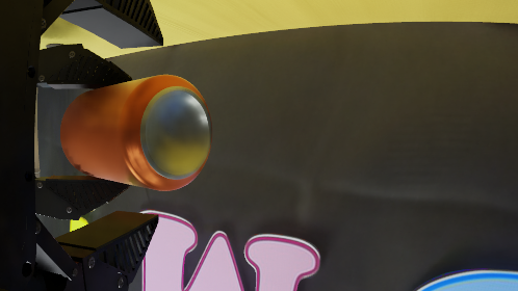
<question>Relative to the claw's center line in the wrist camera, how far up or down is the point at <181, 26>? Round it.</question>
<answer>Up: 0.19 meters</answer>
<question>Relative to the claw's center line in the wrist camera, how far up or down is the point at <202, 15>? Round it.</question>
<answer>Up: 0.19 meters</answer>
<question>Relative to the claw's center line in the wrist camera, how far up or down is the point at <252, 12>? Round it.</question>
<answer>Up: 0.19 meters</answer>
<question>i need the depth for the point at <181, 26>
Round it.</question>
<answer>Roughly 0.57 meters</answer>
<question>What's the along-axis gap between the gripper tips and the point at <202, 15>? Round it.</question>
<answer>Roughly 0.32 meters</answer>
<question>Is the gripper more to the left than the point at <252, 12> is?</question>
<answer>Yes</answer>
